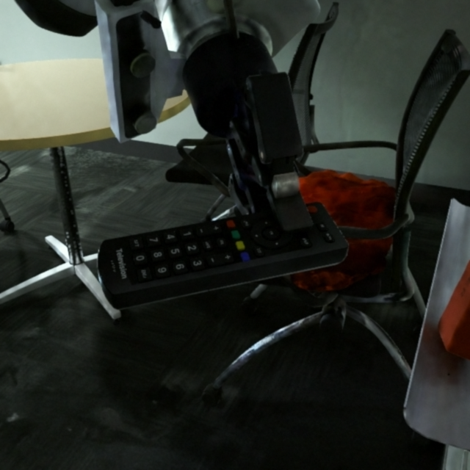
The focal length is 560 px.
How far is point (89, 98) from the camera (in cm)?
167.5
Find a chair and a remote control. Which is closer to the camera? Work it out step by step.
Chair: at (443, 73), depth ≈ 124.1 cm
Remote control: at (243, 254), depth ≈ 35.5 cm
Depths: 35.5 < 124.1
Closer: remote control
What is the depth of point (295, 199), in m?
0.382
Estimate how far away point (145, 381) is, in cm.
165.1
